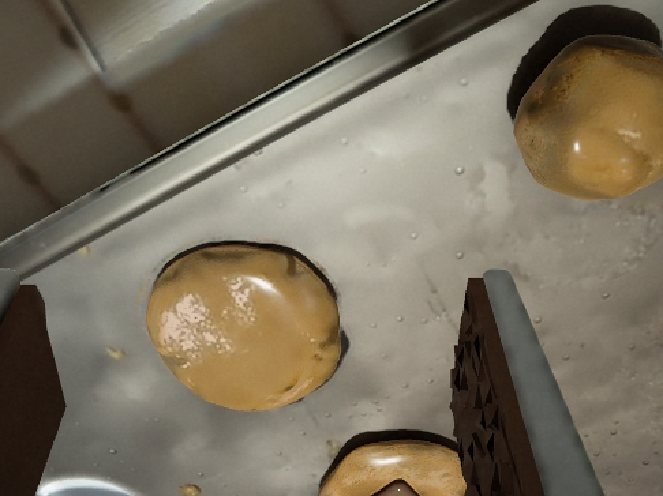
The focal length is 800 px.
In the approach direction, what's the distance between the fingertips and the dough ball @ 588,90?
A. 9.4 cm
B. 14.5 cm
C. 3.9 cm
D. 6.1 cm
A. 9.4 cm

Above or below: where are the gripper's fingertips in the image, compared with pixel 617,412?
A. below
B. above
B. above

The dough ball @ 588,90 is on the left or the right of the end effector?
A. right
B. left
A. right

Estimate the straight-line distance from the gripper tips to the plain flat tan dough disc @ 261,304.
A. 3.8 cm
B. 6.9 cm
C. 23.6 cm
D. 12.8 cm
D. 12.8 cm

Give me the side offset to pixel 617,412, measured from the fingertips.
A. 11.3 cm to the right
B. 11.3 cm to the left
A. 11.3 cm to the right

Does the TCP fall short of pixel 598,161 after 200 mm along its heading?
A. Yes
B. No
B. No

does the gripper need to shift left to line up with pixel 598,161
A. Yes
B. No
B. No

